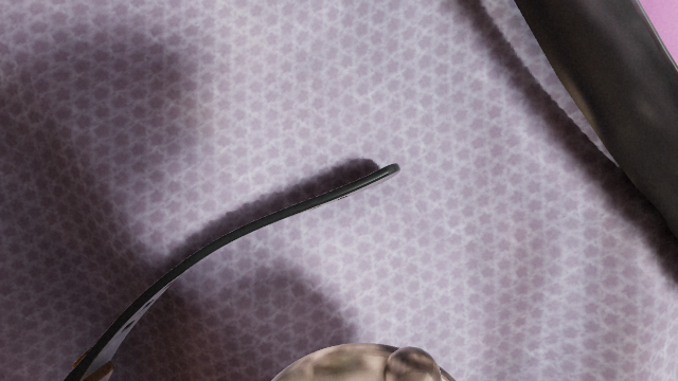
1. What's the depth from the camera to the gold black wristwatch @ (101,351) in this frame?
~11.8 centimeters.
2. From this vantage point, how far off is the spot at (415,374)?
~7.5 centimeters.
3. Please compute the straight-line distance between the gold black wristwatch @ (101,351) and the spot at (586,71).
~13.7 centimeters.
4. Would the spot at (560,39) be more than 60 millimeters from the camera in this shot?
Yep.
